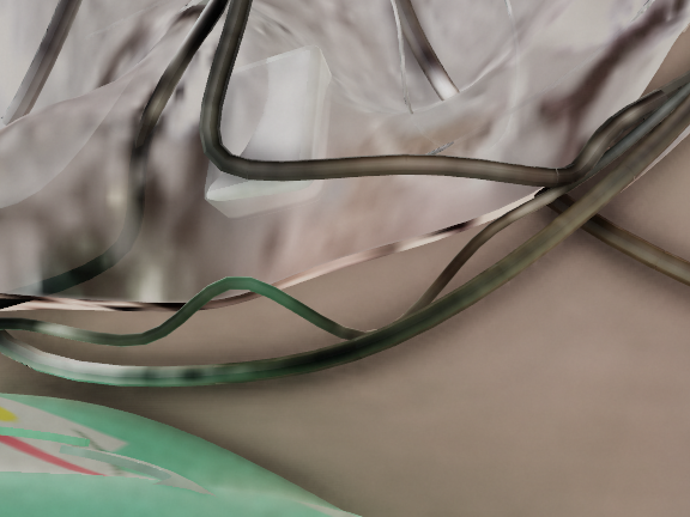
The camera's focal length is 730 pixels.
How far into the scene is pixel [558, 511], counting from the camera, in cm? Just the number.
22.4
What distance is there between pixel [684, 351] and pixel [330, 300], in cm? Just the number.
11.2
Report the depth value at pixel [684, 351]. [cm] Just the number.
22.8
